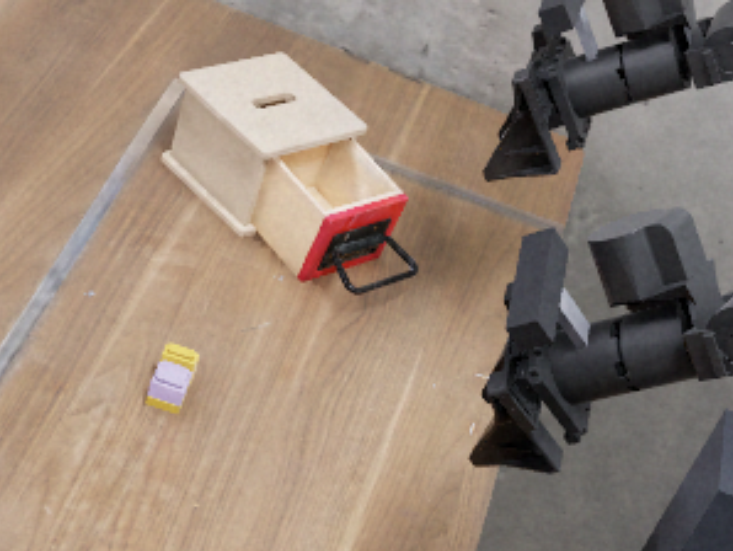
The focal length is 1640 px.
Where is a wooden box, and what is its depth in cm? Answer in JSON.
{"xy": [227, 141], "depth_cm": 172.1}
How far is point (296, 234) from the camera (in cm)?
170.2
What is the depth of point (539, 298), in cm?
113.4
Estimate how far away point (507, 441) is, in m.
1.249
